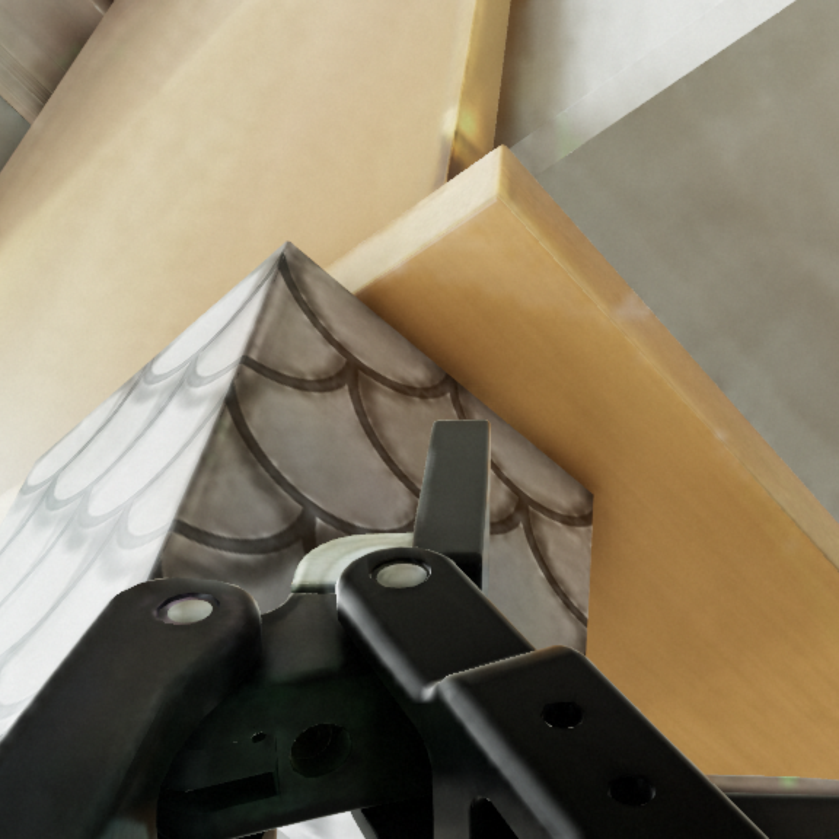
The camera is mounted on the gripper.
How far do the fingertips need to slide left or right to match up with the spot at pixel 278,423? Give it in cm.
7.7 to the left

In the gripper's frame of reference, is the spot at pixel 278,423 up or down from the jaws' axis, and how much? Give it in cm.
2.9 down

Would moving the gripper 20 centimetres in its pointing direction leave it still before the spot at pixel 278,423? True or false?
false

